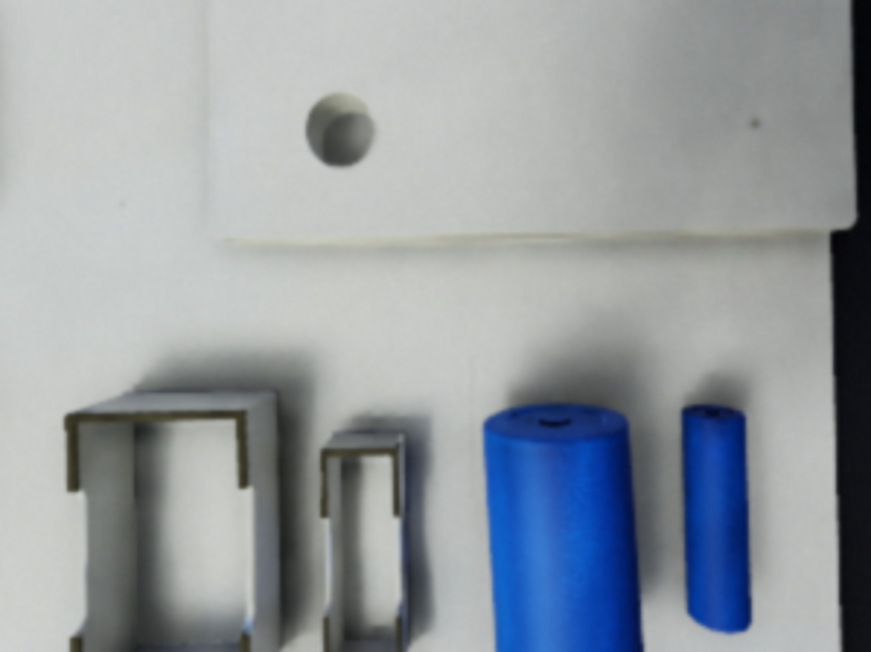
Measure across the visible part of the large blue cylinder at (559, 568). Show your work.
Physical span ≈ 3.1 cm
Endpoints: (489, 573), (637, 563)
Span in pixels = √((637 - 489)² + (573 - 563)²) = 148 px
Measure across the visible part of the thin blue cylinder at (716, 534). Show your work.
Physical span ≈ 5.1 cm
Endpoints: (713, 404), (719, 630)
Span in pixels = √((719 - 713)² + (630 - 404)²) = 226 px
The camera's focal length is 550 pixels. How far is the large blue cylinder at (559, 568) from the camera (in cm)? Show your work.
Depth = focal length · physical span / span in pixels = 550 · 3.1 / 148 = 11.5 cm
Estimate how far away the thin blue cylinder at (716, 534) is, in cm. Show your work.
Depth = focal length · physical span / span in pixels = 550 · 5.1 / 226 = 12.4 cm
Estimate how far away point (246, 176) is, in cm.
12.7
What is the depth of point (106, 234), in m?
0.14
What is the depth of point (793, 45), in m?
0.13
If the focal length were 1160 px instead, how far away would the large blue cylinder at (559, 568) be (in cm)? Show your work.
Depth = focal length · physical span / span in pixels = 1160 · 3.1 / 148 = 24.3 cm
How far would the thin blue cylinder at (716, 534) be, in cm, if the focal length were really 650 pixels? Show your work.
Depth = focal length · physical span / span in pixels = 650 · 5.1 / 226 = 14.7 cm
